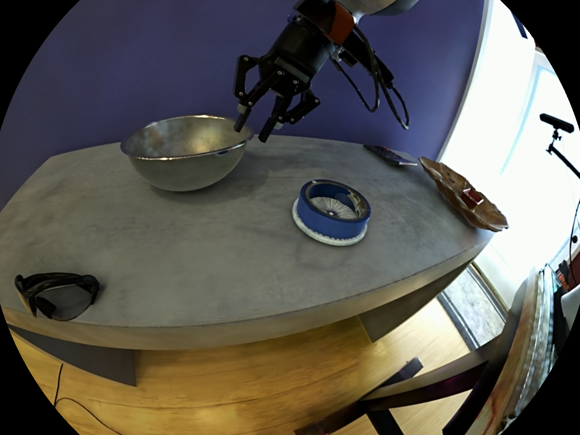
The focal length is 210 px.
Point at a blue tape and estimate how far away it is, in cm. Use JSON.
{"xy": [331, 230], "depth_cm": 23.1}
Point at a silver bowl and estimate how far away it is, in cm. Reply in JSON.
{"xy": [199, 138], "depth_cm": 34.0}
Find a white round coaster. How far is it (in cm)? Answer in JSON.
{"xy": [306, 230], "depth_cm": 24.3}
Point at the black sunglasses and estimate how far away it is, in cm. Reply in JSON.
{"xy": [81, 299], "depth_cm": 10.7}
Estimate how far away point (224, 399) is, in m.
0.56
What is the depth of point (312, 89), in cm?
47.6
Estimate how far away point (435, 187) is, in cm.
47.5
